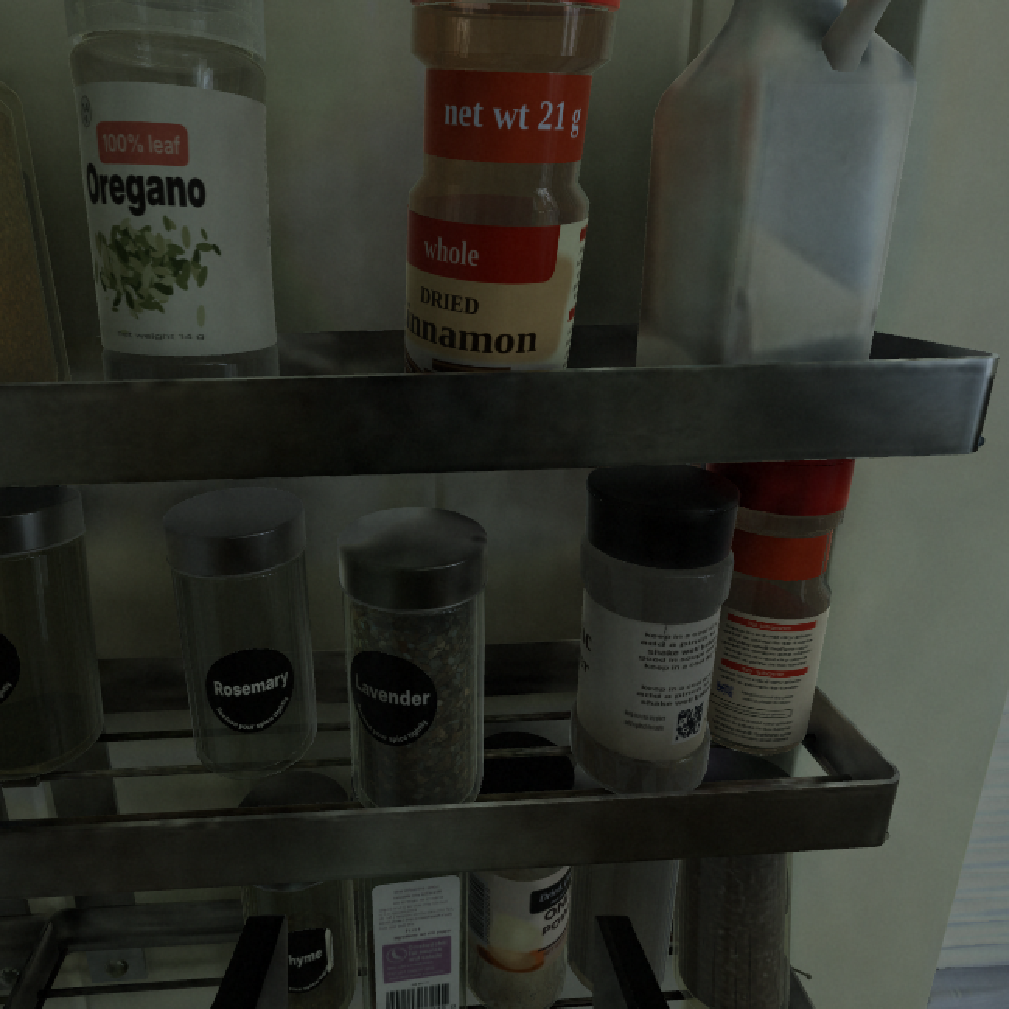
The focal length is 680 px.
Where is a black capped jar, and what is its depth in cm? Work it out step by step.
Location: (639, 719)
Opposite edges: (580, 660), (711, 677)
Size in the image = √((711 − 580)² + (677 − 660)²) = 132 px
Physical size ≈ 4.0 cm
Distance from the camera = focal length × physical size / size in the image = 680 × 4.0 / 132 = 20.6 cm
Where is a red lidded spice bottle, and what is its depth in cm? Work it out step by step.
Location: (478, 302)
Opposite edges: (415, 184), (581, 187)
Size in the image = √((581 − 415)² + (187 − 184)²) = 166 px
Physical size ≈ 3.8 cm
Distance from the camera = focal length × physical size / size in the image = 680 × 3.8 / 166 = 15.6 cm
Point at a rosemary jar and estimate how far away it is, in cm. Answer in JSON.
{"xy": [252, 529], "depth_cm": 20.4}
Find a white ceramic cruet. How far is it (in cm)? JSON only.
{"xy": [798, 92], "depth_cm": 14.8}
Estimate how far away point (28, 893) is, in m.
0.195
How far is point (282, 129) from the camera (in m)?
0.221
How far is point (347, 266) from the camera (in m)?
0.234
